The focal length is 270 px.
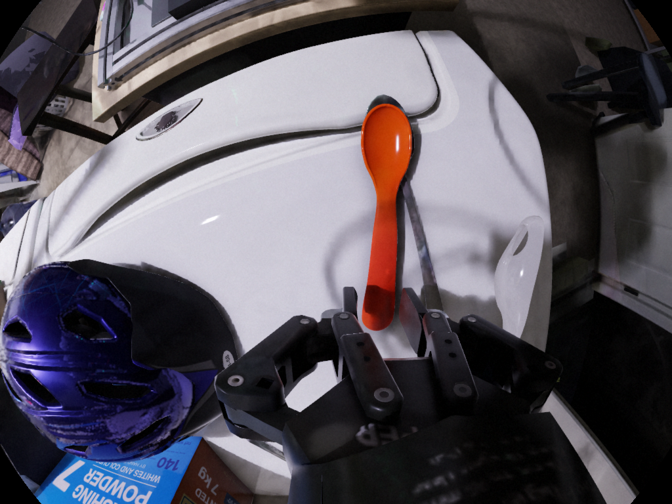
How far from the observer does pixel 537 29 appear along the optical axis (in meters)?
0.796

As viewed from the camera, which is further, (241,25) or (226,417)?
(241,25)

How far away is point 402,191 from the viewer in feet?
0.596

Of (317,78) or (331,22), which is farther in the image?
(331,22)

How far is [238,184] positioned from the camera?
190 mm

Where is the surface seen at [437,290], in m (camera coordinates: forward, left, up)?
(0.196, -0.079, -0.030)

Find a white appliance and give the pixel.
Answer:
(214, 113)

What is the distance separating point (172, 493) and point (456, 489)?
1.052ft

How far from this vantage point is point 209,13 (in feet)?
0.713

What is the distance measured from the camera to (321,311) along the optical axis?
0.668 ft

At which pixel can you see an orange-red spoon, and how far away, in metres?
(383, 119), 0.166 metres

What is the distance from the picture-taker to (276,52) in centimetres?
41.0

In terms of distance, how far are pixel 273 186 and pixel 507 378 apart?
0.184 meters

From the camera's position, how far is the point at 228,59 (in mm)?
381

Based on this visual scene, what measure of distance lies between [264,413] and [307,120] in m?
0.186

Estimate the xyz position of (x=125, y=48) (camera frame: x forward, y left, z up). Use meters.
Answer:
(0.222, 0.312, 0.300)

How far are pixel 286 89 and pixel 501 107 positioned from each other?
187 mm

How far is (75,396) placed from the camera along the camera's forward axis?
9.6cm

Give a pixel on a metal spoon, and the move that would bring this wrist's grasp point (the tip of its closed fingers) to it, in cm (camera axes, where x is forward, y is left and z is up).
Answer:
(429,277), offset (2.1, -4.4, 1.3)

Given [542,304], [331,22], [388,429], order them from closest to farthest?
[388,429] → [542,304] → [331,22]
